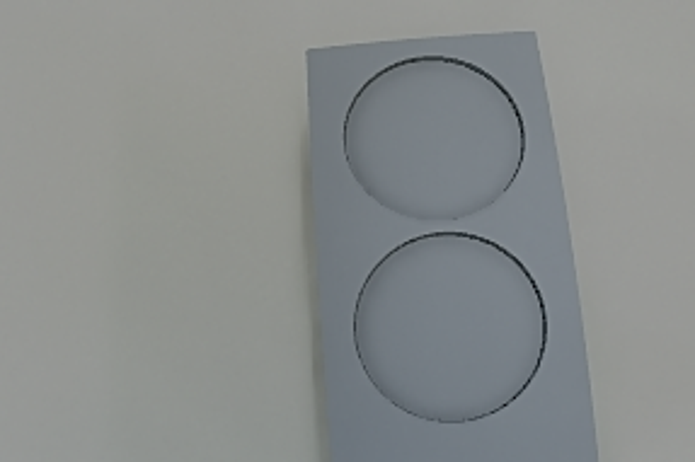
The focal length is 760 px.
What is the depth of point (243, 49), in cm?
44.5
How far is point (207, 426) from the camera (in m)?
0.40
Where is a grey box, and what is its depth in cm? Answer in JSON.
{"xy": [441, 426], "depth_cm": 33.7}
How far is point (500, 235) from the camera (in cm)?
35.3
